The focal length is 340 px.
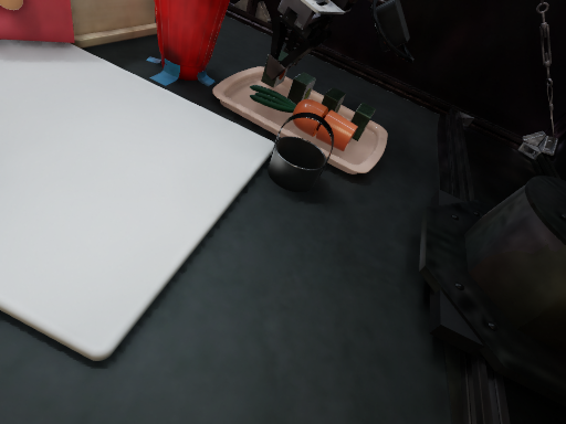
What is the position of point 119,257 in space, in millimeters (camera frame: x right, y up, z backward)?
(-109, -31, -231)

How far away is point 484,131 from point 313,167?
1.462 feet

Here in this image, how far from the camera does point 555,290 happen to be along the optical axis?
23.7cm

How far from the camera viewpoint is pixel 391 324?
10.73 inches

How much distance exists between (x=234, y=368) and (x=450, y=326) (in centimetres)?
15.4

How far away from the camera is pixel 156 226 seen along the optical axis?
258mm

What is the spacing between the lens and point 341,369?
0.233 m

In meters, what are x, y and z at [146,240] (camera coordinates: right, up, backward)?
(-0.098, -0.020, -0.247)

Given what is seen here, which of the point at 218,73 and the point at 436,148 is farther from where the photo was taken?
the point at 436,148

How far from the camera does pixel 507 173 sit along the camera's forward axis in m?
0.554

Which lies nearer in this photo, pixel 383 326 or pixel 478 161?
pixel 383 326

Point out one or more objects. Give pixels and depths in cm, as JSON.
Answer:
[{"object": "sushi slice", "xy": [367, 110], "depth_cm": 45.2}, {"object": "dark metal container", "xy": [291, 147], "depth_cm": 37.5}, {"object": "sushi roll", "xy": [270, 83], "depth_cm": 47.3}]

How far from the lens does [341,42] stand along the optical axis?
0.658 metres

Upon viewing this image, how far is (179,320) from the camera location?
222mm

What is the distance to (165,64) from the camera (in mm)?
435

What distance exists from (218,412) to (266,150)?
25.5 cm

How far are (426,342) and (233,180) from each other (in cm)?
21.3

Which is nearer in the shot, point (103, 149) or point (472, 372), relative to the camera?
point (472, 372)
